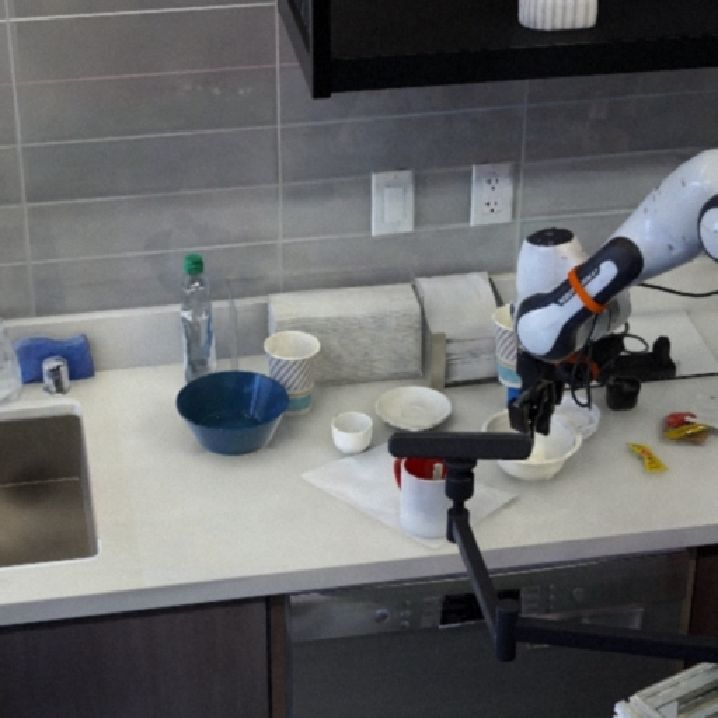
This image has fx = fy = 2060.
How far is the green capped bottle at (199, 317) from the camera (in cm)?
330.8
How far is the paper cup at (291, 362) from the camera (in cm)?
328.2
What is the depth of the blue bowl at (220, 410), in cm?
322.0
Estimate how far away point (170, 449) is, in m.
3.211
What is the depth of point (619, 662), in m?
3.159
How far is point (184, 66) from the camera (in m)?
3.172
